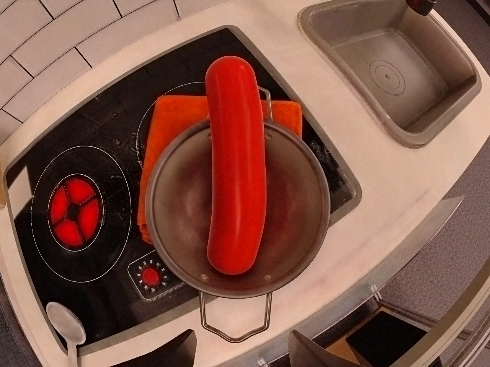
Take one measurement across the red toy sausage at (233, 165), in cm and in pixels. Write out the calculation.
Actual span ≈ 2.5 cm
Opposite edges: (212, 165), (265, 165)
Span in pixels = 265 − 212 = 53 px
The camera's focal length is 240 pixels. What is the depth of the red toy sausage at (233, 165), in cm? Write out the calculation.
Depth = focal length × actual span ÷ span in pixels = 240 × 2.5 ÷ 53 = 11.3 cm
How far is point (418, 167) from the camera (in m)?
0.168
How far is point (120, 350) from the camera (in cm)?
13.5
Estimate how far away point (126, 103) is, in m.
0.171
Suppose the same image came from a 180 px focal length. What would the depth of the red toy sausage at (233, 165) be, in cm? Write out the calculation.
Depth = focal length × actual span ÷ span in pixels = 180 × 2.5 ÷ 53 = 8.5 cm
